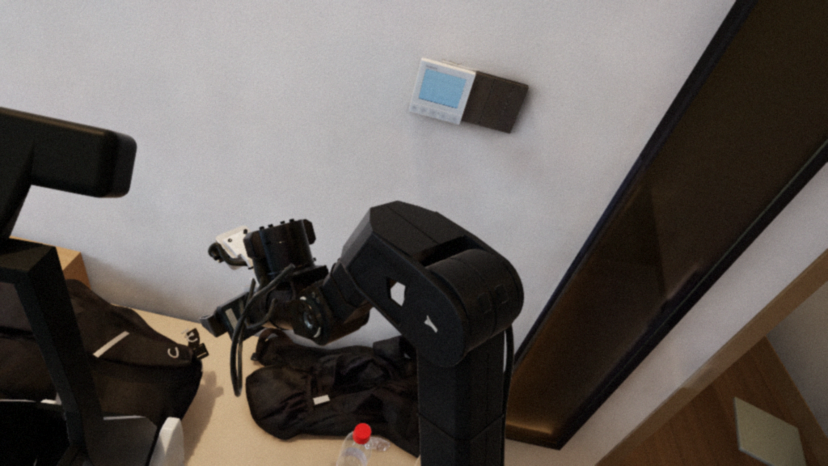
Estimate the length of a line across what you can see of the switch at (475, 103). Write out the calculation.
True span ≈ 8.1 cm
Opposite edges: (469, 122), (485, 75)
Apparent span = √((485 − 469)² + (122 − 75)²) = 50 px
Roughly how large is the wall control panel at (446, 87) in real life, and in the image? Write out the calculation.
True span ≈ 8.5 cm
Opposite edges: (416, 79), (468, 94)
Apparent span = √((468 − 416)² + (94 − 79)²) = 54 px
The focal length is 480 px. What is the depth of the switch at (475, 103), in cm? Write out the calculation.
Depth = focal length × true span / apparent span = 480 × 8.1 / 50 = 77.8 cm
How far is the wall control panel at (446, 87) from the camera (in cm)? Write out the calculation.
Depth = focal length × true span / apparent span = 480 × 8.5 / 54 = 75.6 cm
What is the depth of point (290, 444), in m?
1.038
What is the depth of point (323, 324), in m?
0.462
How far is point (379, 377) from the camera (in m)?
1.094
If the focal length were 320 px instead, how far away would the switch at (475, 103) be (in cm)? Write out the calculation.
Depth = focal length × true span / apparent span = 320 × 8.1 / 50 = 51.8 cm
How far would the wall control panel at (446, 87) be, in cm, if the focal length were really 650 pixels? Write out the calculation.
Depth = focal length × true span / apparent span = 650 × 8.5 / 54 = 102.3 cm
